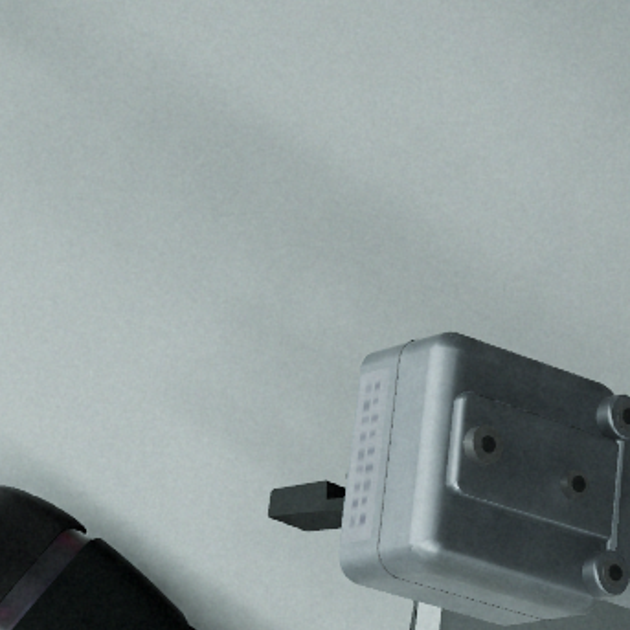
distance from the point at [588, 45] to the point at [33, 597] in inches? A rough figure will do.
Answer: ~10 in
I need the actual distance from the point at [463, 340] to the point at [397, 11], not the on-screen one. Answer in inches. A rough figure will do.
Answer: ~15 in
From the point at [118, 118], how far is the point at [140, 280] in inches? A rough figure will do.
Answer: ~2 in
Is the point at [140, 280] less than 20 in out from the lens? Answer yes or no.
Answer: no
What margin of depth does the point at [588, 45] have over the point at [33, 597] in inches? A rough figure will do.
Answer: ~6 in
